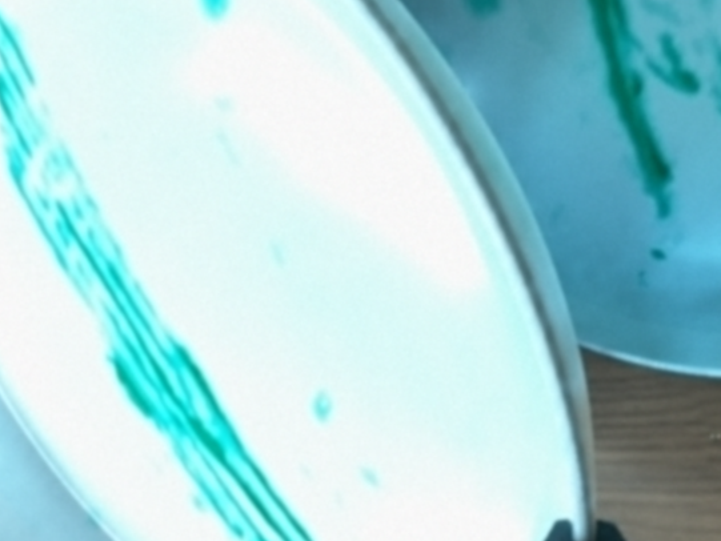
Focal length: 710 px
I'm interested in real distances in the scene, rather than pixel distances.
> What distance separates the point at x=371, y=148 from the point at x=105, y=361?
3.6 in.
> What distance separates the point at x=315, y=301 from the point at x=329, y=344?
0.3 in.
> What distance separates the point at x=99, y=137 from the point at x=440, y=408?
3.0 in.
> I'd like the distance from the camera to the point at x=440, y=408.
4.3 in.
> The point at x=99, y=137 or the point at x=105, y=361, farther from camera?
The point at x=105, y=361.
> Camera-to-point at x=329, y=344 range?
4.8 in.
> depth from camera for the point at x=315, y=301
4.7 in.
